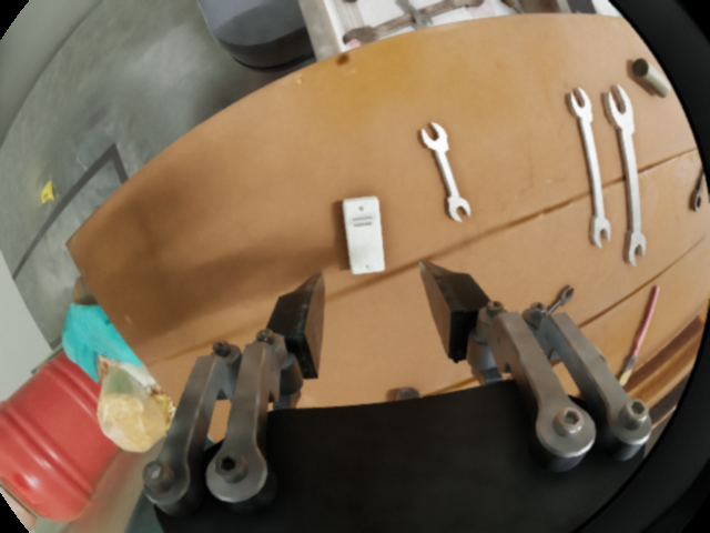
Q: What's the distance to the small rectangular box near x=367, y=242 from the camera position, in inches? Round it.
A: ~7 in
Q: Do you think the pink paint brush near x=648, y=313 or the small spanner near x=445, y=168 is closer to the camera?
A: the small spanner
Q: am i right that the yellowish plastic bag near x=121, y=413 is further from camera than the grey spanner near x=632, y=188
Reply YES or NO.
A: YES
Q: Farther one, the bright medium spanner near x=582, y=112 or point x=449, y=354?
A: the bright medium spanner near x=582, y=112
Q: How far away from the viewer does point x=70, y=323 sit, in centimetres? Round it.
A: ~31 cm
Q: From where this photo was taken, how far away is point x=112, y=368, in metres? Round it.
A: ~0.30 m
